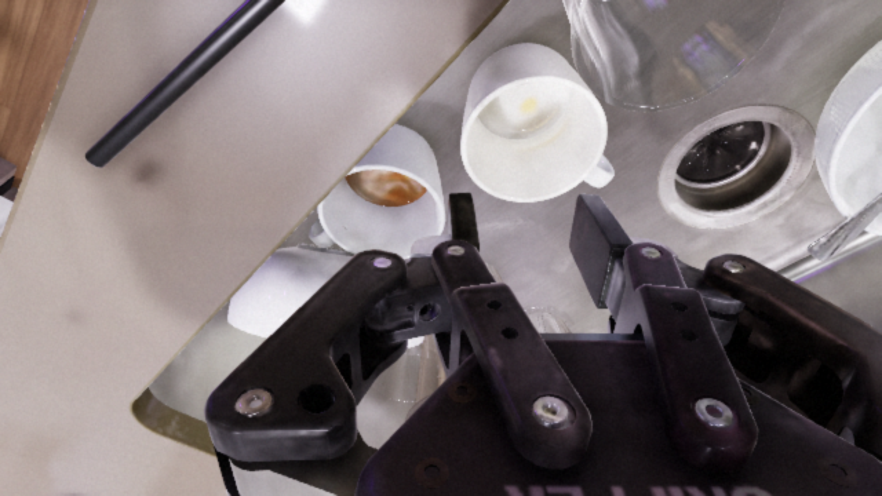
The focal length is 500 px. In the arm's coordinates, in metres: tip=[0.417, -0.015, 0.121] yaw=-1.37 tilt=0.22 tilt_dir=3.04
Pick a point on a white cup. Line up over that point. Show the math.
White cup: pixel (513, 137)
Spot straight below the gripper: (501, 24)
Offset right in the image ~ 0.016 m
Offset up in the image ~ -0.080 m
Image right, in the arm's axes = (cos(yaw), sin(yaw)) = (cos(-1.37), sin(-1.37)) = (0.199, -0.980)
Image up, in the arm's axes = (-sin(yaw), cos(yaw)) = (0.980, 0.199)
Move = offset right * image right + offset up * image up = 0.016 * (0.199, -0.980) + (-0.080) * (0.980, 0.199) = (-0.075, -0.032) m
New position = tip + move = (0.417, -0.015) + (-0.075, -0.032) = (0.342, -0.047) m
Distance to move = sqrt((-0.075)**2 + (-0.032)**2) = 0.082 m
Already lined up (within 0.02 m)? 0.082 >= 0.02, so no
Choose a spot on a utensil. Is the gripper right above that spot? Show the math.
Utensil: pixel (172, 91)
Spot straight below the gripper: (501, 24)
Offset right in the image ~ -0.116 m
Offset up in the image ~ 0.035 m (as if seen from straight overhead; perspective puts the point's pixel below the landing spot)
Image right, in the arm's axes = (cos(yaw), sin(yaw)) = (cos(-1.37), sin(-1.37)) = (0.199, -0.980)
Image up, in the arm's axes = (-sin(yaw), cos(yaw)) = (0.980, 0.199)
Move = offset right * image right + offset up * image up = -0.116 * (0.199, -0.980) + 0.035 * (0.980, 0.199) = (0.011, 0.121) m
New position = tip + move = (0.417, -0.015) + (0.011, 0.121) = (0.428, 0.106) m
Distance to move = sqrt(0.011**2 + 0.121**2) = 0.121 m
Lined up (within 0.02 m)? 0.121 >= 0.02, so no
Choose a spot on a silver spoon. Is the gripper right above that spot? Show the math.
Silver spoon: pixel (868, 214)
Spot straight below the gripper: (501, 24)
Offset right in the image ~ 0.253 m
Offset up in the image ~ -0.093 m
Image right, in the arm's axes = (cos(yaw), sin(yaw)) = (cos(-1.37), sin(-1.37)) = (0.199, -0.980)
Image up, in the arm's axes = (-sin(yaw), cos(yaw)) = (0.980, 0.199)
Move = offset right * image right + offset up * image up = 0.253 * (0.199, -0.980) + (-0.093) * (0.980, 0.199) = (-0.041, -0.266) m
New position = tip + move = (0.417, -0.015) + (-0.041, -0.266) = (0.376, -0.281) m
Distance to move = sqrt((-0.041)**2 + (-0.266)**2) = 0.269 m
Lined up (within 0.02 m)? 0.269 >= 0.02, so no
